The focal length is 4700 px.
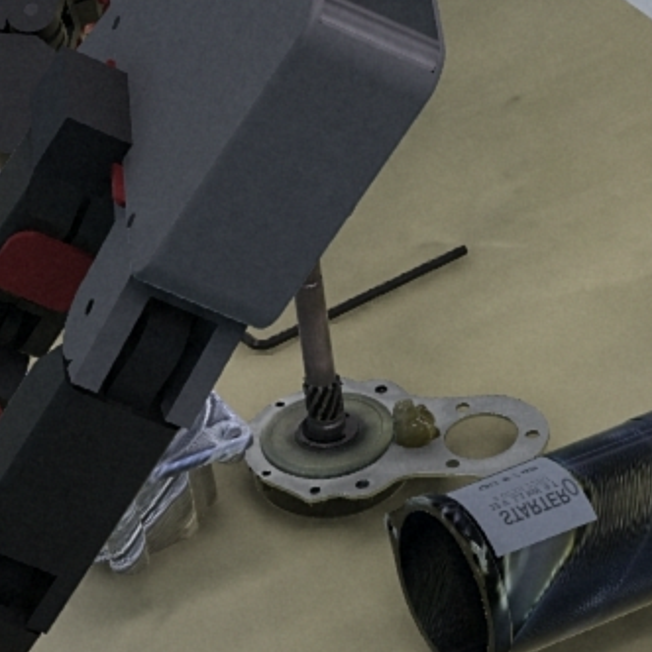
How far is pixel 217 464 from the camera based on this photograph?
1.880m

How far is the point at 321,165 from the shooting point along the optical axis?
1384 mm

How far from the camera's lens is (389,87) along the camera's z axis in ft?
4.493

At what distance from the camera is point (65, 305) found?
1572 millimetres

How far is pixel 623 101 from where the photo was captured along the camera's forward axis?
6.756ft

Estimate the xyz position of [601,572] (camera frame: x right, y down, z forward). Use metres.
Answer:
(0.101, 0.090, 1.725)

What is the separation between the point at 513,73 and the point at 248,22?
692mm

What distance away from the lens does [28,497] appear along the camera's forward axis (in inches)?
57.43

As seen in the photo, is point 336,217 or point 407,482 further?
point 407,482

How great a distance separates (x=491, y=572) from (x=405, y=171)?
1.206 ft

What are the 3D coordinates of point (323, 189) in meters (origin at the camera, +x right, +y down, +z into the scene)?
(-0.001, -0.040, 1.389)

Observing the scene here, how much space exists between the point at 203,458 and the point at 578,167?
11.39 inches

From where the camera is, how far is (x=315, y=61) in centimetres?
136.2

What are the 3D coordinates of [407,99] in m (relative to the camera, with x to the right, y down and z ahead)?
(0.024, -0.066, 1.372)

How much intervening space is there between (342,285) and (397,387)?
10.3 cm

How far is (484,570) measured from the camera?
5.562 feet

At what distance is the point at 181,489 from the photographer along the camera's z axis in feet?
5.993

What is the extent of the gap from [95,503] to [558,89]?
0.654 meters

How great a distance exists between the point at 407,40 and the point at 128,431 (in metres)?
0.162
